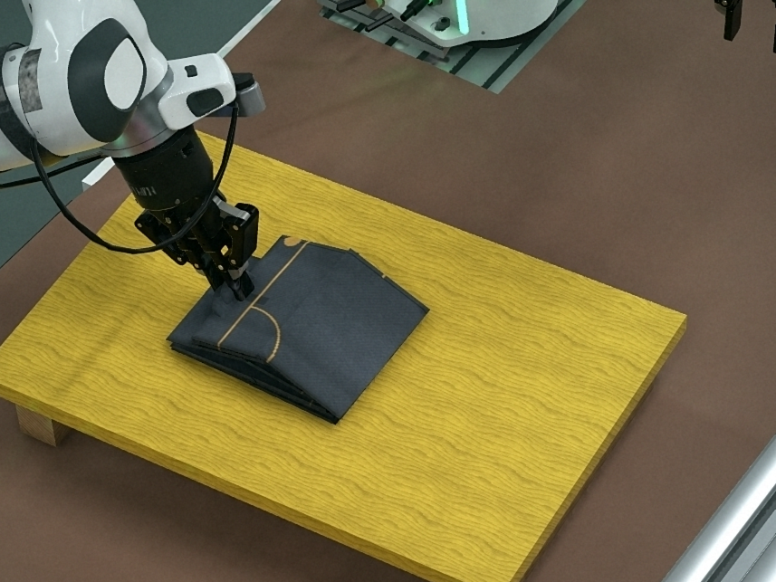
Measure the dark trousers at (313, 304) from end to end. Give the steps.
Real size ≈ 15.9 cm
Edge pixels: (249, 384), (356, 252)
Size in the image = sqrt((356 - 249)^2 + (384 - 252)^2) = 170 px
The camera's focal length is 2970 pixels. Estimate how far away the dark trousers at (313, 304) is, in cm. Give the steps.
Depth = focal length * real size / size in the image = 2970 * 15.9 / 170 = 277.8 cm
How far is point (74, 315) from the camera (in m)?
2.724
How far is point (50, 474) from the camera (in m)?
2.718
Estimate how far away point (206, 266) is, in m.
2.674
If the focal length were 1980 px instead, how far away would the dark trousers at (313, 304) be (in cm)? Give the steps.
Depth = focal length * real size / size in the image = 1980 * 15.9 / 170 = 185.2 cm
